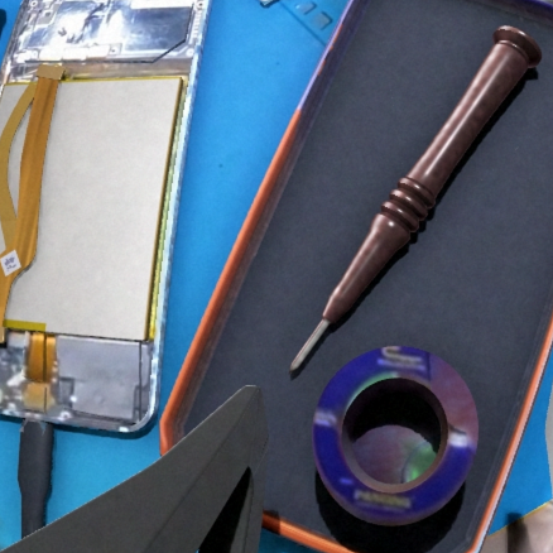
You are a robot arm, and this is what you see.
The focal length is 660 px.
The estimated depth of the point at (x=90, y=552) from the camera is 6 centimeters.
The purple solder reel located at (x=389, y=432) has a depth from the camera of 17 centimeters.
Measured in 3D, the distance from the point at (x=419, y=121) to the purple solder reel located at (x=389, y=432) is 9 centimeters.
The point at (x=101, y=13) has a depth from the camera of 22 centimeters.
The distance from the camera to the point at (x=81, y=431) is 19 centimeters.
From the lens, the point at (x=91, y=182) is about 20 centimeters away.
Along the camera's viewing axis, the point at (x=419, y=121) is 19 centimeters out.
